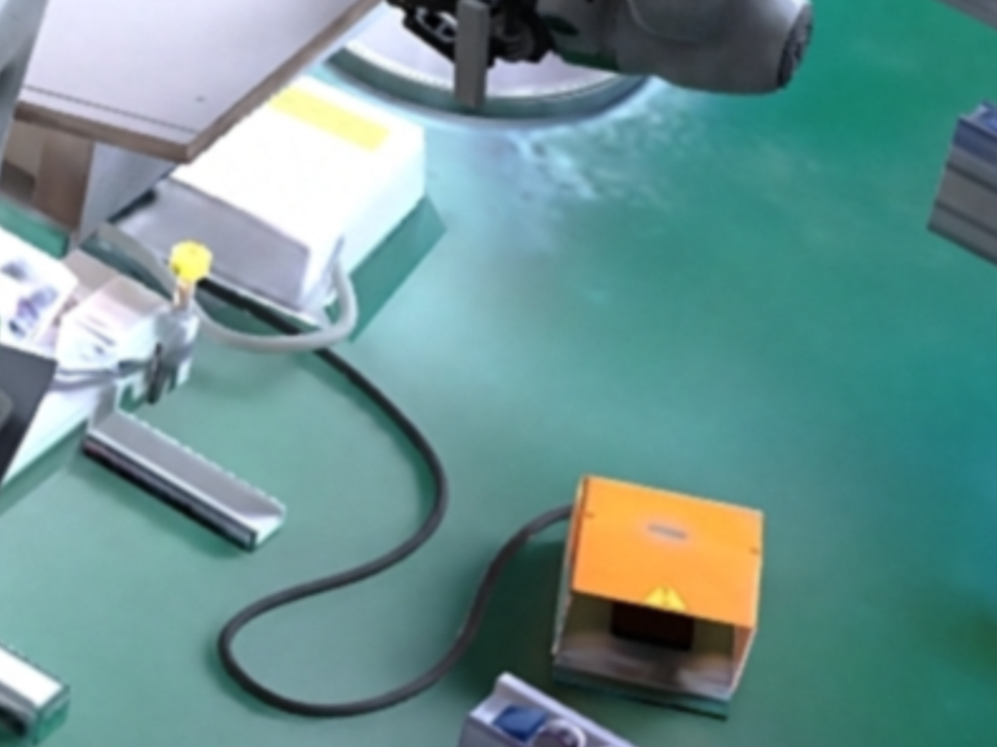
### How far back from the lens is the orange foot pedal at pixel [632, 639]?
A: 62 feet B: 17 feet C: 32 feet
B

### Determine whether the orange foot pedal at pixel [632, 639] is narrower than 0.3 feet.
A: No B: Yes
A

